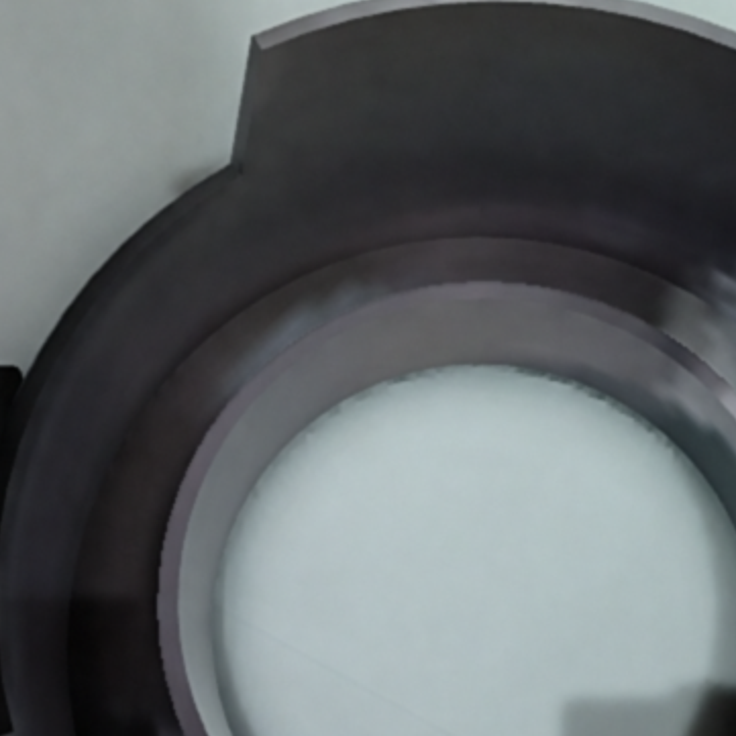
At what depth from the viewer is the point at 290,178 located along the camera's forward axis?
0.365 ft

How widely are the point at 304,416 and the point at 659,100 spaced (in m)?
0.040

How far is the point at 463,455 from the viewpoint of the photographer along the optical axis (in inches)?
4.90

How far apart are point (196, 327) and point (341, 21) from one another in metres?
0.034

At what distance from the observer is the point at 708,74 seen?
0.098 metres

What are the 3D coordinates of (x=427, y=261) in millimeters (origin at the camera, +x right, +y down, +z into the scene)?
(5, -9, 126)

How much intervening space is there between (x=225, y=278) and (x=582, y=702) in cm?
4.4

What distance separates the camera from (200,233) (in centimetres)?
11.0

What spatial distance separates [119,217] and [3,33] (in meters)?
0.025

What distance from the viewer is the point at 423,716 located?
0.116 m

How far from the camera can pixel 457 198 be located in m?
0.121

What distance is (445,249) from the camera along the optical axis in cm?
12.6

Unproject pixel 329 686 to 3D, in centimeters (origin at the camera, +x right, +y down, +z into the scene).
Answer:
(-0.3, 2.5, 11.7)

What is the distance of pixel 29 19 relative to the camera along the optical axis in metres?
0.144

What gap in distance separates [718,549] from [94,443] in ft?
0.169

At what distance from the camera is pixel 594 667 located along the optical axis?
4.61 inches

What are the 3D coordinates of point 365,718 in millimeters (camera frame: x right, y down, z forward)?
(0, 28, 116)
